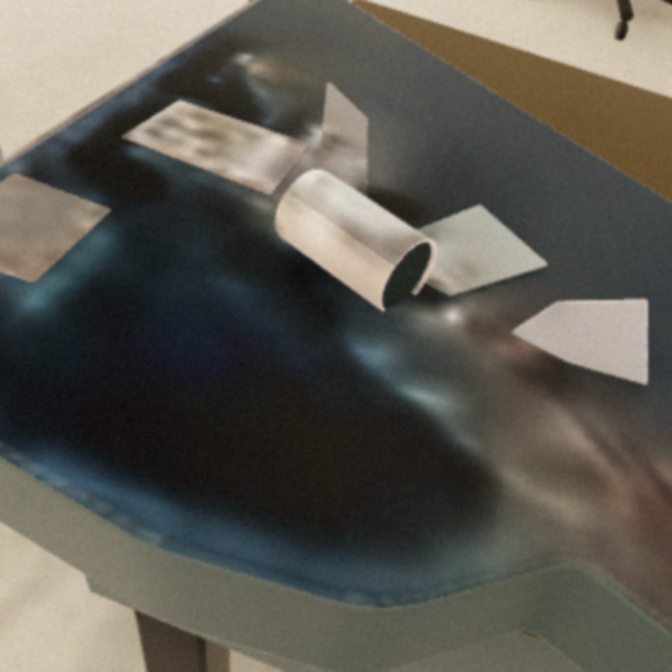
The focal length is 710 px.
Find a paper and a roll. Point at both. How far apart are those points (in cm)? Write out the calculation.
Paper: at (474, 253), depth ≈ 24.5 cm
Roll: at (321, 231), depth ≈ 21.0 cm
Offset in the image plane ≈ 4.8 cm
Depth offset = 24.5 − 21.0 = 3.5 cm
Distance = √(offset in the image plane² + depth offset²) = √(4.8² + 3.5²) = 5.9 cm
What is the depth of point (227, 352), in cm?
19.4
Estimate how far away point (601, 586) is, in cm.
16.9
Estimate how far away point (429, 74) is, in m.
0.342
